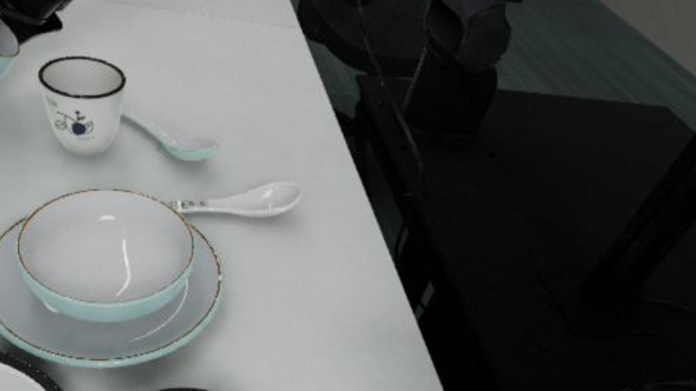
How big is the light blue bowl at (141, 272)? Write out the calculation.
Actual size ≈ 12.7 cm
Edges: (15, 254), (195, 254)
Size in pixels = 195 − 15 = 180 px
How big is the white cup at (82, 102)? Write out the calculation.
Actual size ≈ 9.3 cm
Edges: (82, 56), (82, 154)
Size in pixels = 154 − 56 = 98 px
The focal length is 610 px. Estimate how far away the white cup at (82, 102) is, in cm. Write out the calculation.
Depth = focal length × actual size / size in pixels = 610 × 9.3 / 98 = 57.9 cm
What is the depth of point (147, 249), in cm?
49.6
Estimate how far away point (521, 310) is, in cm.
56.6
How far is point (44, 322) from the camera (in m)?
0.439
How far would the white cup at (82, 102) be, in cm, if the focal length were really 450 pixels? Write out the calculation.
Depth = focal length × actual size / size in pixels = 450 × 9.3 / 98 = 42.7 cm
